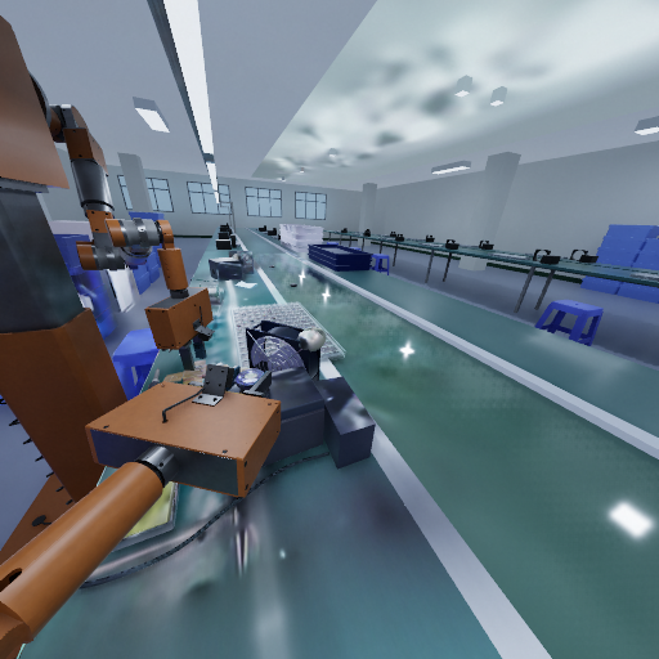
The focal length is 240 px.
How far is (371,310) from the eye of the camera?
1.129 m

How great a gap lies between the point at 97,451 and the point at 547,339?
1232mm

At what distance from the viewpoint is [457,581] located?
268mm

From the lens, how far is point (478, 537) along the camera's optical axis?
32.2cm

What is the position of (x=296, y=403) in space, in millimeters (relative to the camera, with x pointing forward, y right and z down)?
(370, -51, 116)

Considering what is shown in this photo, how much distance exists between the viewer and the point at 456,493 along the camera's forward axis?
37.4cm

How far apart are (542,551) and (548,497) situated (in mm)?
97

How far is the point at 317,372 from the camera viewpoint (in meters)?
0.526

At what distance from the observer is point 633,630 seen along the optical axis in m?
0.253

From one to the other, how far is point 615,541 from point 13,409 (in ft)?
3.535

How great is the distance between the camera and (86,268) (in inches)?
23.44

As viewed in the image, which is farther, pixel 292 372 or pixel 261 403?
pixel 292 372

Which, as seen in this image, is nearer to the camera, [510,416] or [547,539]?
[547,539]

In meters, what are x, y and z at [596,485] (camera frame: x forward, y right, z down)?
(0.396, 0.448, 0.262)

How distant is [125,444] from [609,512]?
2.136 ft

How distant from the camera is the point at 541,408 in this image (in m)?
0.562
